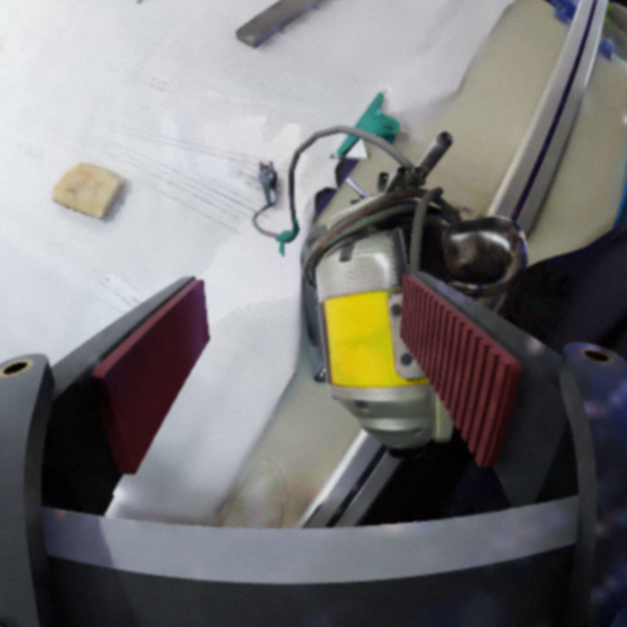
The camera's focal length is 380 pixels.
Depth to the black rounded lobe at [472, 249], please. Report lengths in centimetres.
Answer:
19.4 centimetres.
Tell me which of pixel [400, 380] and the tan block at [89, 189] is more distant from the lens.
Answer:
The tan block at [89, 189].
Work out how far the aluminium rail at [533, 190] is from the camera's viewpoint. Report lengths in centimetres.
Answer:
54.4 centimetres.
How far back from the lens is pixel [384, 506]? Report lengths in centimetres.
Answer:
51.3 centimetres.
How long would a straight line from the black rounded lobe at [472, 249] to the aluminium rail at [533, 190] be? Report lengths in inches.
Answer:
18.9 inches.
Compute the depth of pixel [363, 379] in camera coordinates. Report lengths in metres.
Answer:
0.234 metres.
